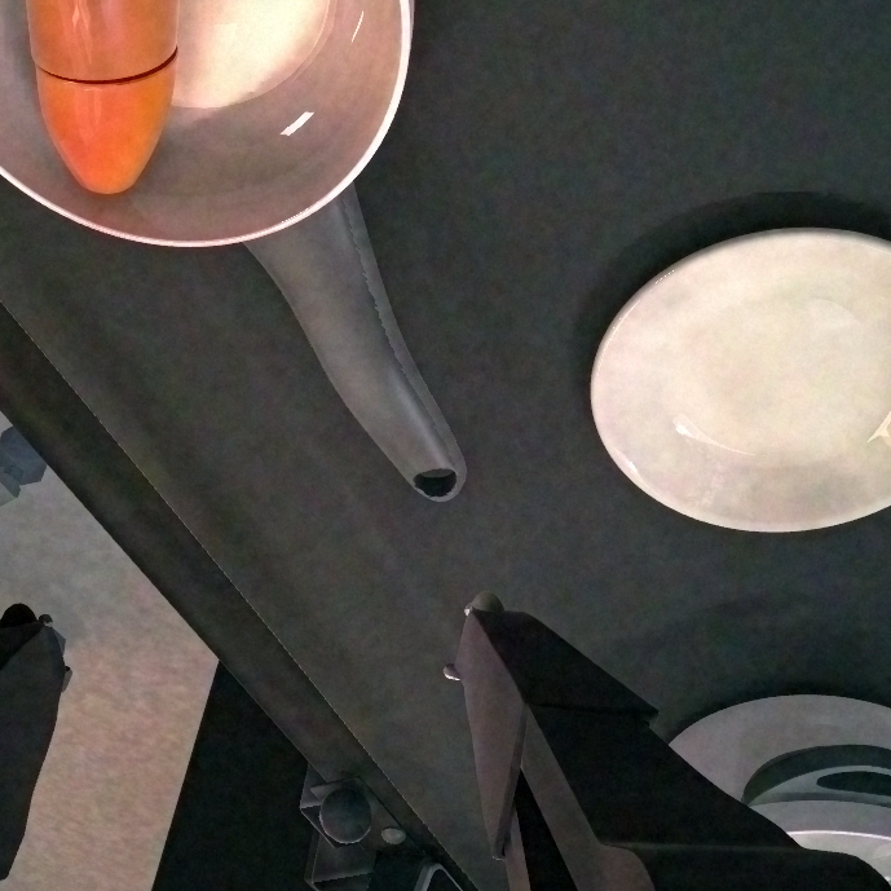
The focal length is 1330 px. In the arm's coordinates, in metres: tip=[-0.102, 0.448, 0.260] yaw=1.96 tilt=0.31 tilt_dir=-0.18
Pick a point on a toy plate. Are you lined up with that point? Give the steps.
Toy plate: at (834, 356)
Going straight down, the gripper lands at: (419, 44)
Offset right in the picture ≈ 0.112 m
Offset up in the picture ≈ -0.076 m
Picture right, in the arm's axes = (cos(yaw), sin(yaw)) = (cos(1.96), sin(1.96)) = (-0.379, 0.925)
Picture up, in the arm's axes = (-sin(yaw), cos(yaw)) = (-0.925, -0.379)
Move = offset right × picture right + offset up × picture up = 0.112 × (-0.379, 0.925) + (-0.076) × (-0.925, -0.379) = (0.028, 0.132) m
Goal = tip + move = (-0.102, 0.448) + (0.028, 0.132) = (-0.074, 0.580) m
Length of the move = √(0.028² + 0.132²) = 0.135 m
Lined up (within 0.02 m)? 0.135 ≥ 0.02, so no
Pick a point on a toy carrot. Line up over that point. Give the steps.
Toy carrot: at (100, 9)
Going straight down, the gripper lands at: (419, 44)
Offset right in the picture ≈ -0.064 m
Offset up in the picture ≈ 0.020 m
Picture right, in the arm's axes = (cos(yaw), sin(yaw)) = (cos(1.96), sin(1.96)) = (-0.379, 0.925)
Picture up, in the arm's axes = (-sin(yaw), cos(yaw)) = (-0.925, -0.379)
Move = offset right × picture right + offset up × picture up = -0.064 × (-0.379, 0.925) + 0.020 × (-0.925, -0.379) = (0.006, -0.067) m
Goal = tip + move = (-0.102, 0.448) + (0.006, -0.067) = (-0.096, 0.381) m
Length of the move = √(0.006² + (-0.067)²) = 0.067 m
Lined up to begin with (within 0.02 m)? 0.067 ≥ 0.02, so no
